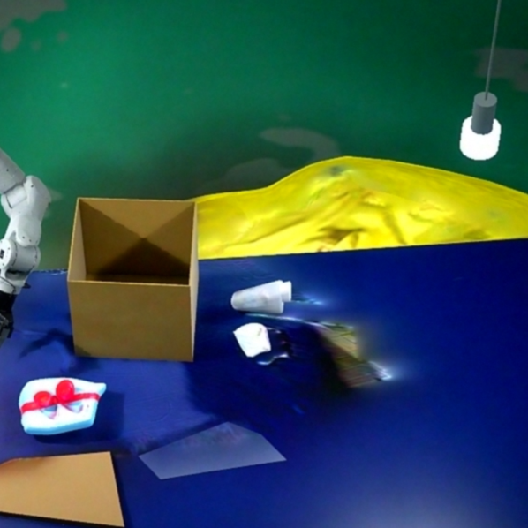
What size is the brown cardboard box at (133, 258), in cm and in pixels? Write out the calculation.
Physical size ~ 42.6 cm
Endpoints: (129, 359), (136, 199)
Apparent size = sqrt((136 - 129)**2 + (359 - 199)**2) = 160 px
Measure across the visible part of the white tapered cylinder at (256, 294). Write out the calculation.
Physical size ~ 16.3 cm
Endpoints: (234, 293), (291, 298)
Apparent size = sqrt((291 - 234)**2 + (298 - 293)**2) = 57 px
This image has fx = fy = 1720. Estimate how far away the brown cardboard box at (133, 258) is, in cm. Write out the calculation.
Depth = focal length * physical size / apparent size = 1720 * 42.6 / 160 = 457.9 cm
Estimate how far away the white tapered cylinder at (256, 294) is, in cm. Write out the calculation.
Depth = focal length * physical size / apparent size = 1720 * 16.3 / 57 = 491.9 cm
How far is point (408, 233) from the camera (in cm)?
574.3
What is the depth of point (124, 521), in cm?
427.3
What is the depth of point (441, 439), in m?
4.384
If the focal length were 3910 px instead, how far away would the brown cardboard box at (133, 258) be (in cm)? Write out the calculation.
Depth = focal length * physical size / apparent size = 3910 * 42.6 / 160 = 1041.0 cm
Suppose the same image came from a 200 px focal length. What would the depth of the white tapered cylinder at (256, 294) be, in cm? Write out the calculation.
Depth = focal length * physical size / apparent size = 200 * 16.3 / 57 = 57.2 cm
